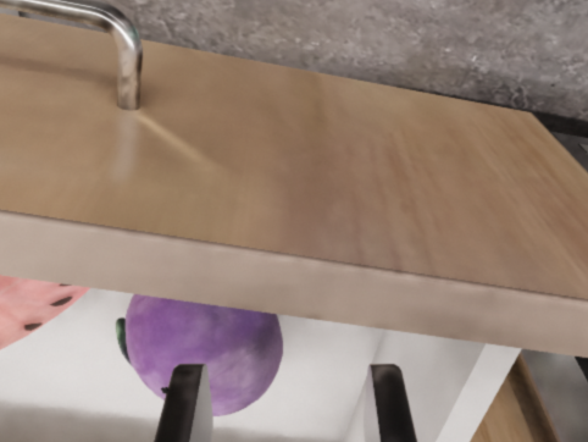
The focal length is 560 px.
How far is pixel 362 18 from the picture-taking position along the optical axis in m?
0.918

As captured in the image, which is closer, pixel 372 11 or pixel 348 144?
pixel 348 144

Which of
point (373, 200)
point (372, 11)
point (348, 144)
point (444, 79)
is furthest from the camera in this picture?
point (444, 79)

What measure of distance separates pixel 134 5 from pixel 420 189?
2.801 ft

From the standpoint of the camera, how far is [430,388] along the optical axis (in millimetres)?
236

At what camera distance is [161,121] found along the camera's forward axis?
187mm

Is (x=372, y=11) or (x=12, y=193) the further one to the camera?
(x=372, y=11)

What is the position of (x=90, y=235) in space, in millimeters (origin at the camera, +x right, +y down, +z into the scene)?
(-48, 3, 133)

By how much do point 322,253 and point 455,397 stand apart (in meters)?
0.104

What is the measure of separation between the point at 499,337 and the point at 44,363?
273 mm

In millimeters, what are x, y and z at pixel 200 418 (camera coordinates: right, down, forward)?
(-19, 40, 115)

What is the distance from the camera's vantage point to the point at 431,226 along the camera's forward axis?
16.3 centimetres

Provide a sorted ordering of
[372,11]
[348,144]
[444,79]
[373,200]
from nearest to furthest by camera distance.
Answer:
[373,200] < [348,144] < [372,11] < [444,79]

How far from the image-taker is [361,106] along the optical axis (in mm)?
235

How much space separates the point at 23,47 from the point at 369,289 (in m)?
0.169

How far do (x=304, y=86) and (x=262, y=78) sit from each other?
1.8cm

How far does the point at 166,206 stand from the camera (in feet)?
0.477

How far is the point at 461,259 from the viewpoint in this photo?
0.495 feet

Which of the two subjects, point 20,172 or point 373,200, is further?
point 373,200

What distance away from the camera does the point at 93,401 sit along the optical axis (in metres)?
0.347

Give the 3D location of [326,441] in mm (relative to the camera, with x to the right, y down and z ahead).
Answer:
(21, 143, 368)

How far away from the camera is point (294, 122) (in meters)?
0.208

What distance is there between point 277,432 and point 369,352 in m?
0.090
